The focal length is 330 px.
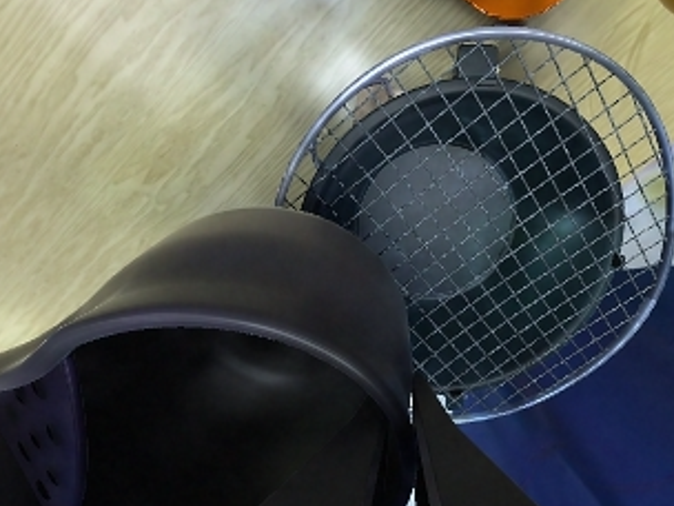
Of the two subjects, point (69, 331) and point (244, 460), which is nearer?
point (69, 331)

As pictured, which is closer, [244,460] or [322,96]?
[244,460]

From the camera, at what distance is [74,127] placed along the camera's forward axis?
36.8cm

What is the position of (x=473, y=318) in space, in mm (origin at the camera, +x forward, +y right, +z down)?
(290, 140, 64)

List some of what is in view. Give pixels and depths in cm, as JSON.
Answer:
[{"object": "round wire grill", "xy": [448, 38], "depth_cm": 15.1}]

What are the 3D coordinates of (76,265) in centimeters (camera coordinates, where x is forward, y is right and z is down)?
(41.8, -25.0, 1.5)

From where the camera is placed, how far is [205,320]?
0.068 m

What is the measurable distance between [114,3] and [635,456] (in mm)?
545

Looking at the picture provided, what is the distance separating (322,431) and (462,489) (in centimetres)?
11.3

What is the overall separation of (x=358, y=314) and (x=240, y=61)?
1.051 ft

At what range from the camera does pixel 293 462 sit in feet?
0.463

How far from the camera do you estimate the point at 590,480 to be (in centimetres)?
20.1

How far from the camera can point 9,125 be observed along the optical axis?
1.223 ft

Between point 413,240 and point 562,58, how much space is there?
24.5 centimetres

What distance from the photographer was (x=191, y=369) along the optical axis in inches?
6.43

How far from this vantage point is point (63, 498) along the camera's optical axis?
0.092 metres

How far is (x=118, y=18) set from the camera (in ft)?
1.090

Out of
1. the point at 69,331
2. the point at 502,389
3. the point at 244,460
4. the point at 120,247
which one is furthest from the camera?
the point at 120,247
